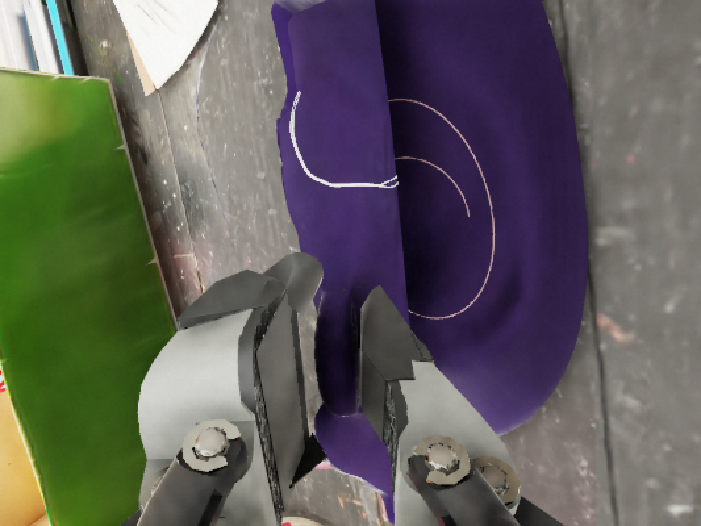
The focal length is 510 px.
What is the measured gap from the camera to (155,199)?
1.003 feet

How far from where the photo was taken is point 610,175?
0.16 m

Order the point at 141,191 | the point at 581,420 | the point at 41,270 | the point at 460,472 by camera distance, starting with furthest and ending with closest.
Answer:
1. the point at 141,191
2. the point at 41,270
3. the point at 581,420
4. the point at 460,472

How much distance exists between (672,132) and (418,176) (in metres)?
0.08

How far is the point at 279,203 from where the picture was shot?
0.24 metres

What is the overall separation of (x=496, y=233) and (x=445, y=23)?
0.07m

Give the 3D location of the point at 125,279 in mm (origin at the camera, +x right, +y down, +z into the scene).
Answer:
(-126, 9, 279)

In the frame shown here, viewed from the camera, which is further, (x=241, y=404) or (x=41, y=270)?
(x=41, y=270)

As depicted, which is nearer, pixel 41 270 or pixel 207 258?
pixel 41 270

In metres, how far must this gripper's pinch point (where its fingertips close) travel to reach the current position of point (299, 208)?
0.03

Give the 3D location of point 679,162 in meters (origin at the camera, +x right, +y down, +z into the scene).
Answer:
(0.091, -0.028, 0.145)

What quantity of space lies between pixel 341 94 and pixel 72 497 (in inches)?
8.89

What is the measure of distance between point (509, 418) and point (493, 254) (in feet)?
0.20

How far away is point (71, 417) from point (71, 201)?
108 millimetres

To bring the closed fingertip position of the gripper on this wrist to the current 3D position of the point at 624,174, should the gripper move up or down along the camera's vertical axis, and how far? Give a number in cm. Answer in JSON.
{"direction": "up", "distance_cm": 4.0}

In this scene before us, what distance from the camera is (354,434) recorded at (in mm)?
153

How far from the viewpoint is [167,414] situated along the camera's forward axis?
84mm

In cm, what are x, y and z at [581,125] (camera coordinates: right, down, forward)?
(7.0, -4.2, 15.8)

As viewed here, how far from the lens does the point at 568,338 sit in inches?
6.69

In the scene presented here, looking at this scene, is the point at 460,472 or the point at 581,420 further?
the point at 581,420

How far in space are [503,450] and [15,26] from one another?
1.255 feet

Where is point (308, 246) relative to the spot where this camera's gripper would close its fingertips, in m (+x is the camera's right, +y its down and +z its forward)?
(-0.008, -0.018, 0.003)

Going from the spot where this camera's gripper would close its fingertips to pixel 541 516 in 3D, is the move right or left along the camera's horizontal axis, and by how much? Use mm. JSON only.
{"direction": "right", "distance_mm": 36}

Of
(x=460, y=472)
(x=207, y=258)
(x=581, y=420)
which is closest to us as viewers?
(x=460, y=472)

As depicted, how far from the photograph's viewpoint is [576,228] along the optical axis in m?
0.16

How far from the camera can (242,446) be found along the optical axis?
0.254 ft

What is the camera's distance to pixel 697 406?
15.6 centimetres
